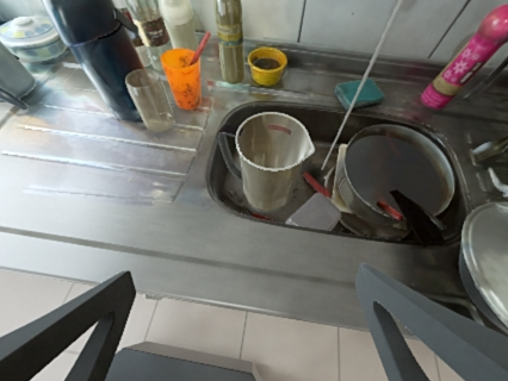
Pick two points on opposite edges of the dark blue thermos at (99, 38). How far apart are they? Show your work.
Physical size: about 12.1 cm
Edge pixels: (75, 56), (129, 19)
Size in pixels = sqrt((129 - 75)^2 + (56 - 19)^2) = 65 px
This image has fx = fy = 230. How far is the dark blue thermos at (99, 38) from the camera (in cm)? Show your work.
Depth = focal length * physical size / size in pixels = 230 * 12.1 / 65 = 42.8 cm
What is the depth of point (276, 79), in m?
0.602
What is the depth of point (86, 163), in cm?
48.3
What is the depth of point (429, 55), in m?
0.603
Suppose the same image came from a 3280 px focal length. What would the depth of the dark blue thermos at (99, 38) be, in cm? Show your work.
Depth = focal length * physical size / size in pixels = 3280 * 12.1 / 65 = 610.6 cm
